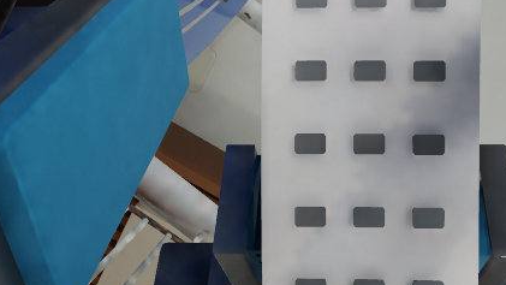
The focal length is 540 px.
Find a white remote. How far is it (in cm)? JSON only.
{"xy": [414, 152], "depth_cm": 9.2}
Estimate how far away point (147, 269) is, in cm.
90.8
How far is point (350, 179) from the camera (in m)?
0.094
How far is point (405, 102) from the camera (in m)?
0.093
